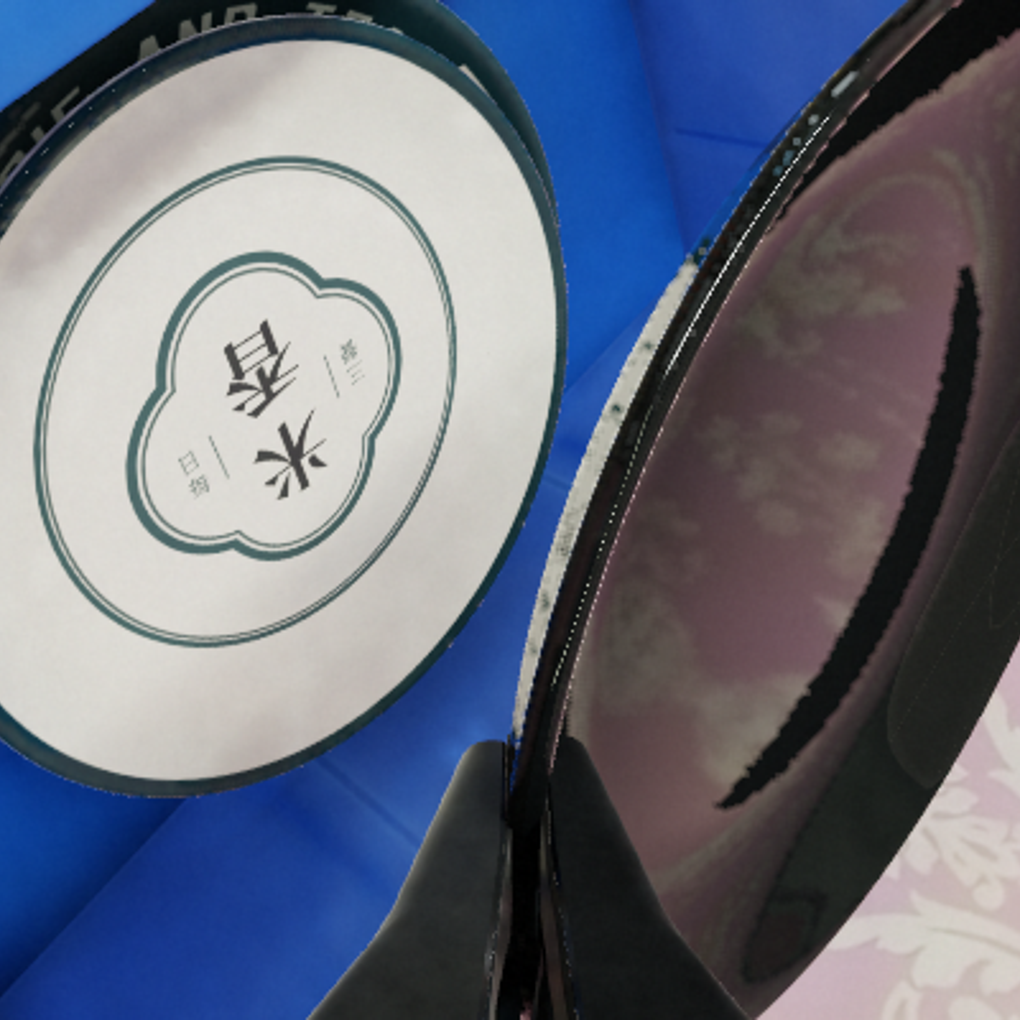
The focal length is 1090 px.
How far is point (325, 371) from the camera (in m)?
0.262
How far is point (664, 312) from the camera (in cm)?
9.0
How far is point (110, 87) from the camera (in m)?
0.185
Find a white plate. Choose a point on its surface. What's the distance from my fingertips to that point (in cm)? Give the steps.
Where the fingertips would meet: pixel (530, 786), depth ≈ 11.3 cm
White plate: pixel (187, 498), depth ≈ 24.4 cm
Ahead = object depth − fingertip depth = 24.4 − 11.3 = 13.1 cm
Right of the fingertips ≈ -7.8 cm
Down from the fingertips ≈ -3.1 cm
Distance = √(ahead² + right² + down²) = √(13.1² + (-7.8)² + (-3.1)²) = 15.6 cm
